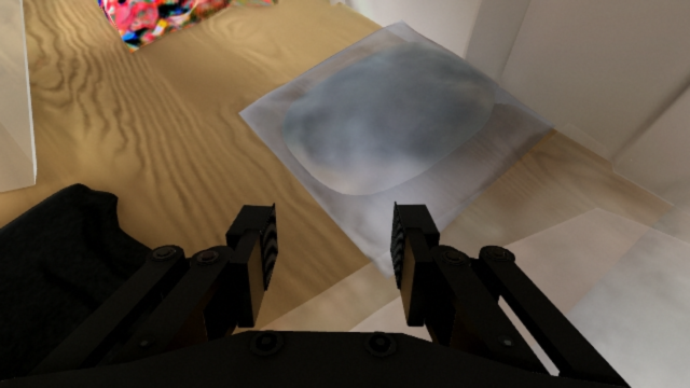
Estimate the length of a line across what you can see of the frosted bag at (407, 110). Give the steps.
Real span ≈ 19.4 cm
Endpoints: (312, 197), (464, 59)
Apparent span = √((464 − 312)² + (197 − 59)²) = 205 px
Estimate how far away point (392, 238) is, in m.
0.107
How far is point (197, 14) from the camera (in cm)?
44.7
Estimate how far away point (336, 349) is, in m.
0.054
